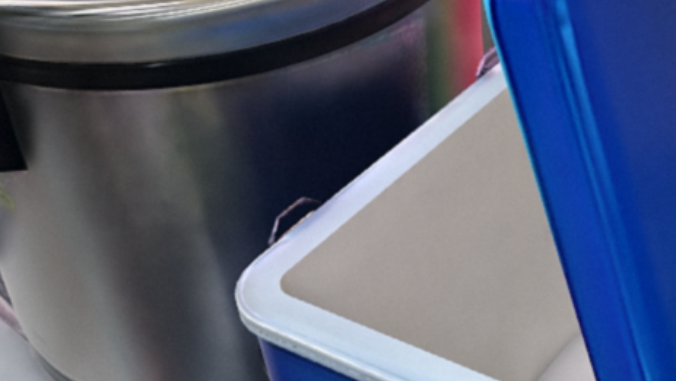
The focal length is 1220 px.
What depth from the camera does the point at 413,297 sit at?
27.68 inches

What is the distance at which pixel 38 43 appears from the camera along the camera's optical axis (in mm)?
688

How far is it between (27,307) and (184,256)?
16.9 cm

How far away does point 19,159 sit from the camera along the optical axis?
752 millimetres

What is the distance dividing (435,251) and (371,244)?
6.4 centimetres

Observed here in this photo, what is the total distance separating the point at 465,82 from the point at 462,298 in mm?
156

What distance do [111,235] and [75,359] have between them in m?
0.142

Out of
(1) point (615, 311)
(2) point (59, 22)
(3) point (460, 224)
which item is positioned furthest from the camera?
(3) point (460, 224)

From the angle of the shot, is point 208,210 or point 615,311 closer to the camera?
point 615,311

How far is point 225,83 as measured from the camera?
693 mm

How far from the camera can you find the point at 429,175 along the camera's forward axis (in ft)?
2.250

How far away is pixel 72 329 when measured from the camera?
0.844 meters

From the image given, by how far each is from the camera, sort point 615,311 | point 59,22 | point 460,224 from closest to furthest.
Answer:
point 615,311 → point 59,22 → point 460,224

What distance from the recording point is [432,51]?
0.763m

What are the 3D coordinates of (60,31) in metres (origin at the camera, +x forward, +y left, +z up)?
(0.678, 0.148, 0.086)

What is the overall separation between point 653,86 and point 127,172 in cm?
39.1

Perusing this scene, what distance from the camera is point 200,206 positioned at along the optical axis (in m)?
0.742

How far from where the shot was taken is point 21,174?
30.16 inches

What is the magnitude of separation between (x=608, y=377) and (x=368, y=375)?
0.435 feet

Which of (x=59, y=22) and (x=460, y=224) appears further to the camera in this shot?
(x=460, y=224)

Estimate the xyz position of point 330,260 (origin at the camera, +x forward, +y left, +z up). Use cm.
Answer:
(63.5, 0.3, -3.6)

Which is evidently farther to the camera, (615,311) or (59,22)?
(59,22)

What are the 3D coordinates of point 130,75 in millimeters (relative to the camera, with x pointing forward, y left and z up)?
(685, 112, 63)
